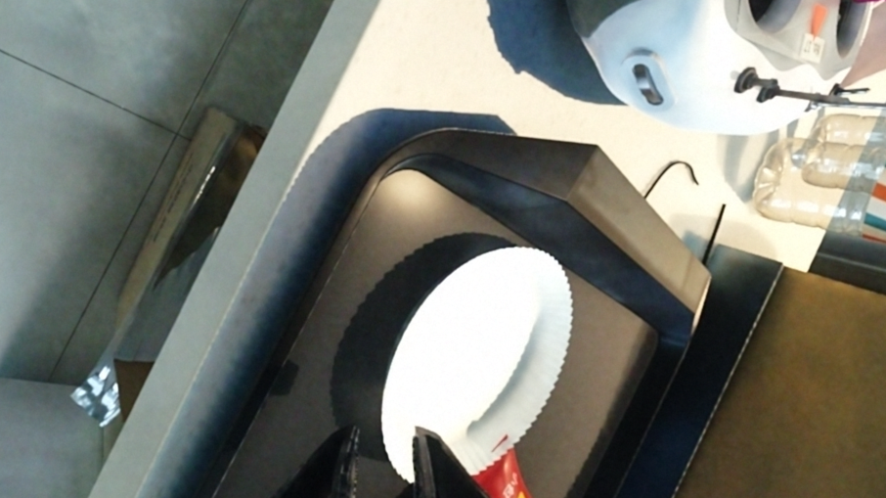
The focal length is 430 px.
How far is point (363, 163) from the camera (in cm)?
14.1
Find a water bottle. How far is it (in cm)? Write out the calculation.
Pixel: (843, 203)
Edges: (820, 228), (830, 141)
Size in the image = √((830 − 820)² + (228 − 141)²) = 88 px
Real size ≈ 6.4 cm
Depth = focal length × real size / size in the image = 430 × 6.4 / 88 = 31.3 cm
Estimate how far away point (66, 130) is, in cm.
77.1
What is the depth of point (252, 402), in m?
0.122
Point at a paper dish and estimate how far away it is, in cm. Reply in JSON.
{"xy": [453, 376], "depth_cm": 18.7}
